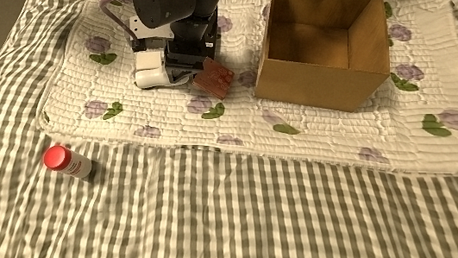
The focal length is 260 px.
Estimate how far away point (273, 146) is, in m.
0.445
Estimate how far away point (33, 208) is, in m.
0.425
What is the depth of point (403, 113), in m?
0.475
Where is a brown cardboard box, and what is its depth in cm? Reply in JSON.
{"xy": [329, 40], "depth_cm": 55.9}
